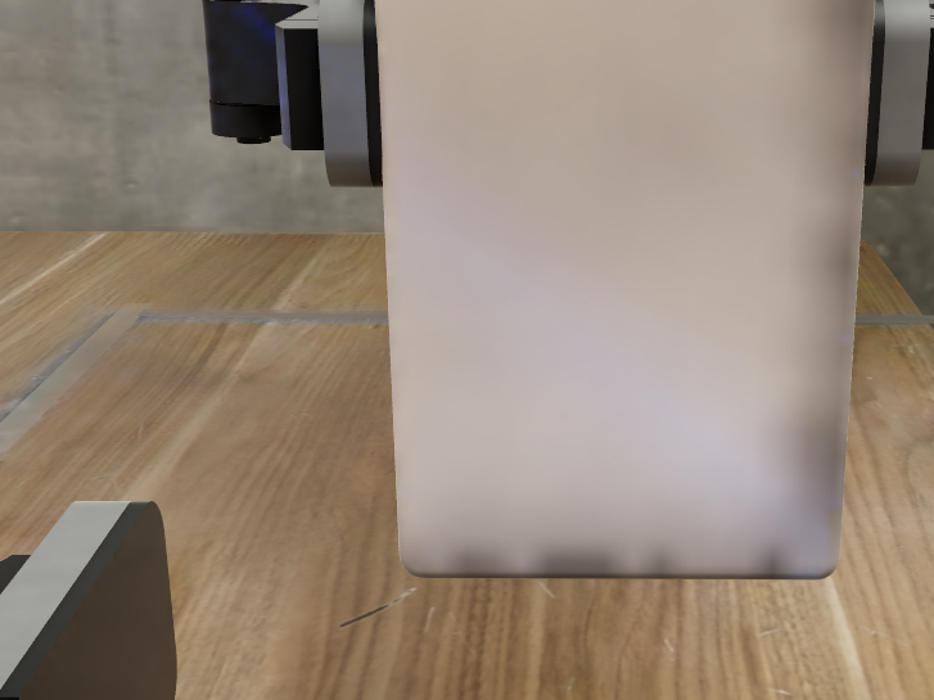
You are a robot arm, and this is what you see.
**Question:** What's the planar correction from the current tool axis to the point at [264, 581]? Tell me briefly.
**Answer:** It's 4.6in to the left and 7.2in down.

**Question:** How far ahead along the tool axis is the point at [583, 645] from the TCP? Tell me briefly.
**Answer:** Around 12.6in to go.

